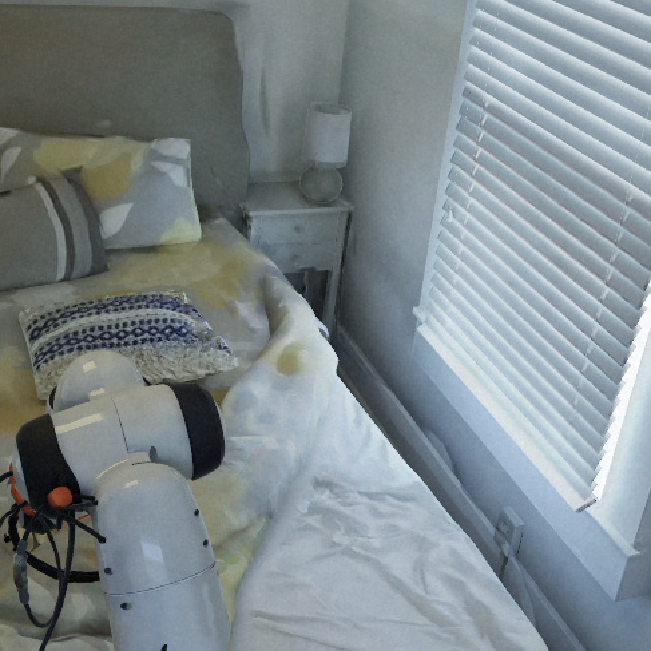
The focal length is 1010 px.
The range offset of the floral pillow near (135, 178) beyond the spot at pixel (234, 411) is 2.3 ft.
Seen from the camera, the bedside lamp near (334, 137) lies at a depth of 11.0 ft.
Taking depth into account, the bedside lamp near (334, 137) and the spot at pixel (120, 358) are 7.7 ft apart.
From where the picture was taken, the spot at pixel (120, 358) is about 3.7 ft away.
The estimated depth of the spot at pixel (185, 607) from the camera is 3.0 ft.
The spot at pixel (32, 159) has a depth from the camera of 9.3 ft.
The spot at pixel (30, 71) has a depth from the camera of 9.9 ft.
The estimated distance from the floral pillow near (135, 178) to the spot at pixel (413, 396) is 3.7 ft.
